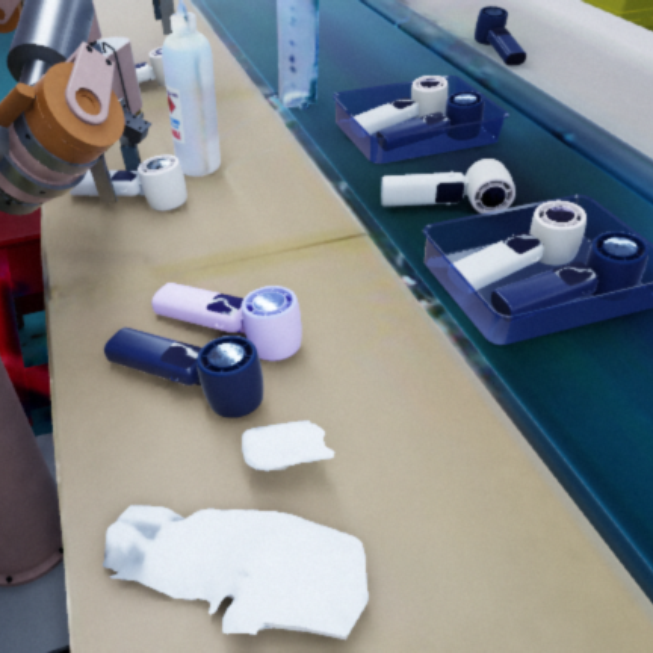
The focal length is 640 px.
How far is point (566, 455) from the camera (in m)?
0.543
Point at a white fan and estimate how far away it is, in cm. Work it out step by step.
Location: (481, 189)
Edges: (382, 185), (513, 185)
Apparent size = 513 − 382 = 131 px
Actual size ≈ 15.9 cm
Distance = focal length × actual size / apparent size = 640 × 15.9 / 131 = 77.7 cm
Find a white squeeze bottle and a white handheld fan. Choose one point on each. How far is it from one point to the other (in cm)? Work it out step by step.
White squeeze bottle: pixel (189, 77), depth ≈ 80.8 cm
White handheld fan: pixel (150, 173), depth ≈ 80.0 cm
Difference in the image plane ≈ 13.1 cm
Depth difference = 80.8 − 80.0 = 0.8 cm
Distance = √(difference in the image plane² + depth difference²) = √(13.1² + 0.8²) = 13.1 cm
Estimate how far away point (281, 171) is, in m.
0.910
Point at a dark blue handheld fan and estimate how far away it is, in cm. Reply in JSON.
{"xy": [130, 348], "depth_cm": 60.6}
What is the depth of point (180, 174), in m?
0.818
